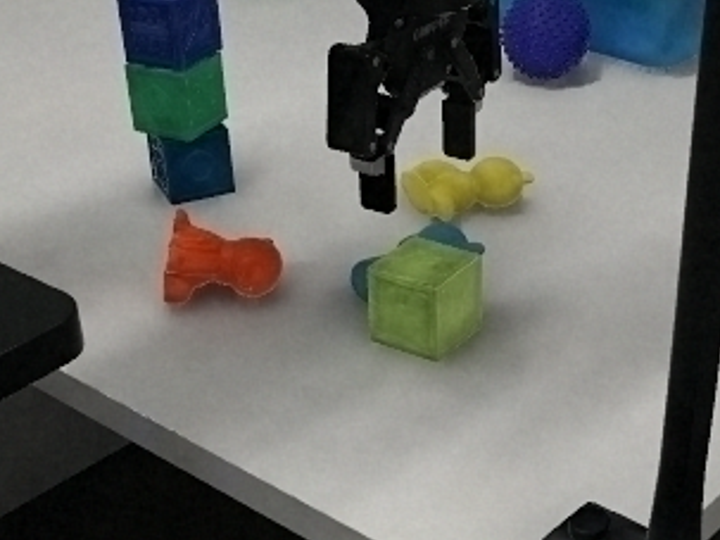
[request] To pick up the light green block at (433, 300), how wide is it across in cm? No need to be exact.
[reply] 8
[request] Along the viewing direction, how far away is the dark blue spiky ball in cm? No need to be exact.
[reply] 123
